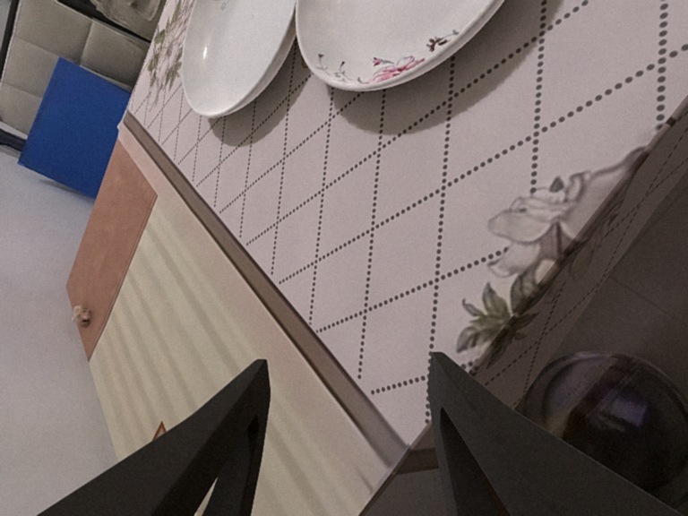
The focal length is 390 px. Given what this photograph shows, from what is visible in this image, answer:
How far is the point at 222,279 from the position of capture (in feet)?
1.396

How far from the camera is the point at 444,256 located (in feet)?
0.855

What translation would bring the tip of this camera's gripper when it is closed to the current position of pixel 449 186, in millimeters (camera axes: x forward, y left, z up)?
(154, -71, 81)

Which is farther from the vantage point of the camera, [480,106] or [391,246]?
[391,246]

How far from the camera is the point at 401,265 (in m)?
0.281

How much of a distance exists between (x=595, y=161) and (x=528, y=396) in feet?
1.807

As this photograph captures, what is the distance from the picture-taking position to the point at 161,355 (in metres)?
0.493

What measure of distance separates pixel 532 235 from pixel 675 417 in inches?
23.03

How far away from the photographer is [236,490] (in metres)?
0.089

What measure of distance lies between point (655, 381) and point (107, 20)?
57.23 inches

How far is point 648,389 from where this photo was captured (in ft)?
1.984

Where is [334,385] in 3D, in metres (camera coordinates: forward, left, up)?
(0.308, 0.007, -0.101)

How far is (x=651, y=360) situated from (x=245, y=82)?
2.887ft

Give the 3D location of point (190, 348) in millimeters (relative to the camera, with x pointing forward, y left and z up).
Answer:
(451, 179, -106)

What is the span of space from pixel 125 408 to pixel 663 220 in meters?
1.011

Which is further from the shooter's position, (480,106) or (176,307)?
(176,307)

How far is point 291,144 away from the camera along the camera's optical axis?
37.7cm

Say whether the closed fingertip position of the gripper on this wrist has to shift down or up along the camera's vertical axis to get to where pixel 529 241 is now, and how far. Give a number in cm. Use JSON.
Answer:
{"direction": "up", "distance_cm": 4.2}

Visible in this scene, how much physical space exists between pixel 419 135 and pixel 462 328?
141 millimetres

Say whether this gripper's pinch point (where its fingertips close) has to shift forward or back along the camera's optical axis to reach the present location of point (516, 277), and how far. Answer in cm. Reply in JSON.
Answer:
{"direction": "forward", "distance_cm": 11.8}

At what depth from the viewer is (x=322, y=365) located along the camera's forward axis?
1.045 ft

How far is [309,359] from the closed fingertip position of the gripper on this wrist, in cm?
22.6

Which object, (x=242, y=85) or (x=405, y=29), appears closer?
(x=405, y=29)

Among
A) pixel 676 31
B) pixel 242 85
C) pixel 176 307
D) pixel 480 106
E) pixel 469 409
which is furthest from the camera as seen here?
pixel 176 307

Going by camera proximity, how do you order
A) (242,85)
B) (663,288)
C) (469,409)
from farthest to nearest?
1. (663,288)
2. (242,85)
3. (469,409)

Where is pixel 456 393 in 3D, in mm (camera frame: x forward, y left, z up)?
(83, -24, -29)

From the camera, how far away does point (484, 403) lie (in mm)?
75
